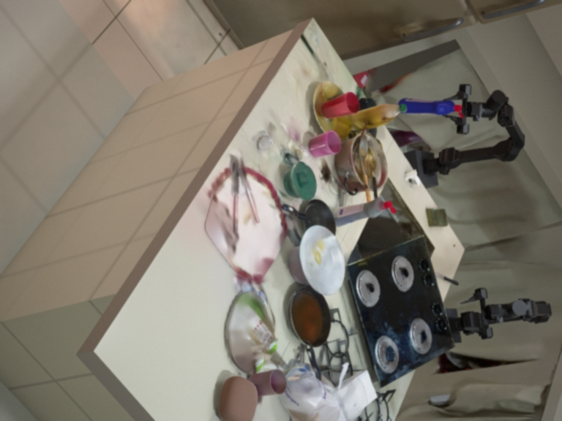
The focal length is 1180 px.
What distance is there between pixel (378, 123) and the black glass stove at (403, 296)? Measure in meters.
Answer: 0.7 meters
Please report the distance between the lens and the black glass stove at (403, 296). Measure in meters.
Answer: 4.5 meters
What's the as-the-crow-flies distance from the white plate at (325, 281) to pixel (331, 259)? Measure in meters.
Answer: 0.1 meters
Has the large frying pan at (314, 330) got more than 3 meters of space between it and the camera? Write 1 for yes and 0 for no.
Answer: 1
Is the blue cleaner bottle at (446, 110) less than 2.8 meters out from the lens? Write 1 for yes and 0 for no.
Answer: 0
distance pixel (370, 385) and the large frying pan at (314, 330)
Measure in meters.
Answer: 0.3 meters
Find the distance between pixel (254, 237) and the camera. Measure in meters.
Answer: 4.0 meters
